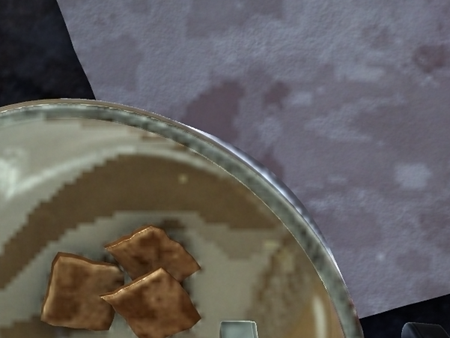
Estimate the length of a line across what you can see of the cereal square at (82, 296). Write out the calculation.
True size ~ 2.0 cm
Edges: (75, 328), (91, 260)
Apparent size = sqrt((91 - 75)**2 + (328 - 260)**2) = 70 px
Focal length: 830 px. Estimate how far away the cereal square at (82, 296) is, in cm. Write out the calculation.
Distance from the camera = focal length * true size / apparent size = 830 * 2.0 / 70 = 23.7 cm
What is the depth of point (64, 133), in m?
0.177
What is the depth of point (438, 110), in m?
0.194
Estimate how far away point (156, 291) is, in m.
0.214
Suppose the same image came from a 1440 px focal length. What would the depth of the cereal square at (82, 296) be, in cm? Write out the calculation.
Distance from the camera = focal length * true size / apparent size = 1440 * 2.0 / 70 = 41.1 cm
